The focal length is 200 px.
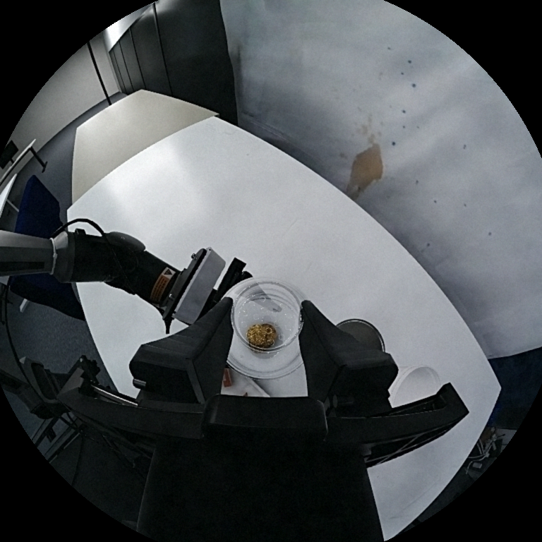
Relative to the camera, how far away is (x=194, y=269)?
176 mm

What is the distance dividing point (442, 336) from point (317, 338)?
1.603 ft

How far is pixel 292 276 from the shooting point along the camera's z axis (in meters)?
0.390

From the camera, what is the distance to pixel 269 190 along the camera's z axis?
18.76 inches

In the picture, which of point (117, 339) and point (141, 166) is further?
point (141, 166)

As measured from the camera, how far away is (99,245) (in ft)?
0.559

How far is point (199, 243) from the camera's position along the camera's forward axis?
41.2cm

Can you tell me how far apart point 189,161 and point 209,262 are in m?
0.513

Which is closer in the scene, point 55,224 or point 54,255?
point 54,255

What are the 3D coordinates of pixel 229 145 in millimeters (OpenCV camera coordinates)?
(-136, -409, 559)

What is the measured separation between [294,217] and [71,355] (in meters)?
1.747

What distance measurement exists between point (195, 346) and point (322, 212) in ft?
1.475

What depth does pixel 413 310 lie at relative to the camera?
369 mm

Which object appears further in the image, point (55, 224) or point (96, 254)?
point (55, 224)

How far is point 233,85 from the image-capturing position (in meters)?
0.938

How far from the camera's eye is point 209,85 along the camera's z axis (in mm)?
1091

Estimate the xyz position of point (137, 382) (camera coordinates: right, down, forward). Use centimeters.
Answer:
(-4.6, 3.9, 5.2)
